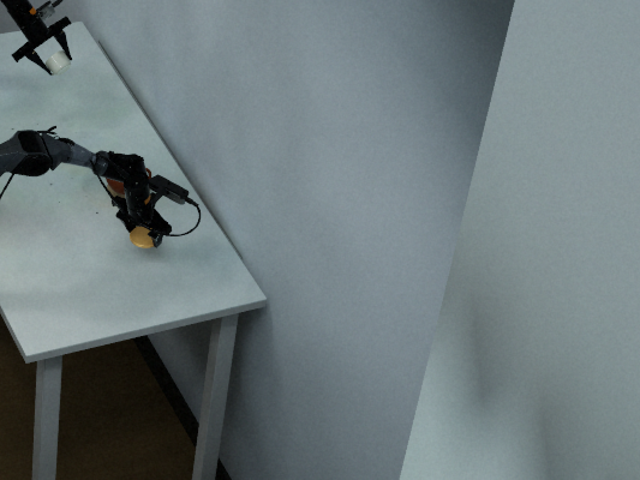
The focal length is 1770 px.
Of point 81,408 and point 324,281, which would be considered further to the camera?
point 81,408

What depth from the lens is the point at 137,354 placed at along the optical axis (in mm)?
4984

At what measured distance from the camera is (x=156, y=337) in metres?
4.88

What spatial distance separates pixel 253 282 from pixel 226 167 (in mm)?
283

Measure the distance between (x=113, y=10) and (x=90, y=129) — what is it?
357 millimetres

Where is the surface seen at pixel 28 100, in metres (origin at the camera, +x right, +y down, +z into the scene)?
(-0.756, -0.363, 4.574)

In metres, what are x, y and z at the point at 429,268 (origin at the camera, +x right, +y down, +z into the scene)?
(0.209, 0.054, 3.392)

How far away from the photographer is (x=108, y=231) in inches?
166.15

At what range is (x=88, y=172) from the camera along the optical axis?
438.1 cm

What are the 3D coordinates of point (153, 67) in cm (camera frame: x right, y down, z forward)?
(-42.4, -43.8, 448.8)

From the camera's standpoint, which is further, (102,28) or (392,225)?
(102,28)

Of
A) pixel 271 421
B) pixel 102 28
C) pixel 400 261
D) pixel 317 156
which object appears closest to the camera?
pixel 400 261

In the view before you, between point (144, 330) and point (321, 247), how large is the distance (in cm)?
47.6

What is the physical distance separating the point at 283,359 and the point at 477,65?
1232 mm

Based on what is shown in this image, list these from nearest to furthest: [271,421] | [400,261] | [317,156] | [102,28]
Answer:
1. [400,261]
2. [317,156]
3. [271,421]
4. [102,28]

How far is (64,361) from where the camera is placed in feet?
16.15

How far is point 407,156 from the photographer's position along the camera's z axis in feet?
11.09

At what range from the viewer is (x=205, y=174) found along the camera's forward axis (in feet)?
14.15

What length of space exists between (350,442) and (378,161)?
0.71 meters

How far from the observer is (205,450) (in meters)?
4.45

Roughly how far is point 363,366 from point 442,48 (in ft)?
2.75

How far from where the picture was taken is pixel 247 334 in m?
4.28

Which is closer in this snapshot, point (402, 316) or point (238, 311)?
point (402, 316)
